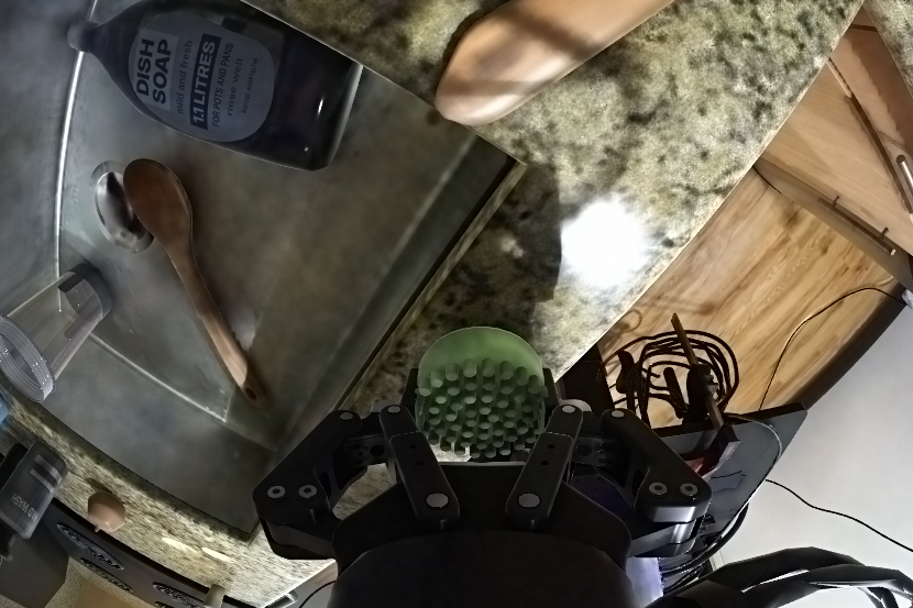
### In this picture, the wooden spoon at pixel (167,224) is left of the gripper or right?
Left

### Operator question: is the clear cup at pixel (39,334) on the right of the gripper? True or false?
False

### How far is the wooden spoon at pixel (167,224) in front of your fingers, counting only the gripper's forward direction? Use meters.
Approximately 0.150 m

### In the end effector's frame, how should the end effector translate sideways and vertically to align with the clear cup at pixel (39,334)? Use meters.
Left by 0.440 m, down by 0.033 m

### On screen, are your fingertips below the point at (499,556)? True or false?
False

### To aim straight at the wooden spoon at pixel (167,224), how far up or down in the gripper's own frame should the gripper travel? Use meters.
Up by 0.061 m

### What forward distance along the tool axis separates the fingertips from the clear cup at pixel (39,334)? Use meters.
Approximately 0.063 m

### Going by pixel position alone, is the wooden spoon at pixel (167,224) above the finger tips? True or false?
True

